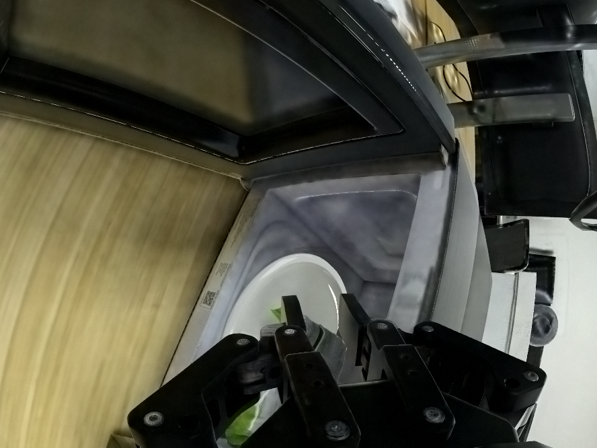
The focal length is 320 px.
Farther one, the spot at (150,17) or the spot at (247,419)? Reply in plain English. Ranking the spot at (150,17) and the spot at (247,419) by depth, the farther comes out as the spot at (247,419).
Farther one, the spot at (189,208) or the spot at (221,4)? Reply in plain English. Ranking the spot at (189,208) and the spot at (221,4) by depth, the farther comes out as the spot at (189,208).
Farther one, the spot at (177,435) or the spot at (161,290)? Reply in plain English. Ranking the spot at (177,435) and the spot at (161,290) by depth, the farther comes out as the spot at (161,290).
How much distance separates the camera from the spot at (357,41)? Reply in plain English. The range from the camera to the spot at (357,41) is 5.1 inches.
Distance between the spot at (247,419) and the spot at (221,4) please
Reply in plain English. The real-world distance between the spot at (247,419) and the spot at (221,4) is approximately 13.4 inches.
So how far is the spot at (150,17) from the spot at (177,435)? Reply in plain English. The actual distance between the spot at (150,17) and the spot at (177,435) is close to 7.6 inches.
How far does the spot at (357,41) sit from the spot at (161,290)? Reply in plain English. In the real scene, the spot at (161,290) and the spot at (357,41) are separated by 11.5 inches, point to point.
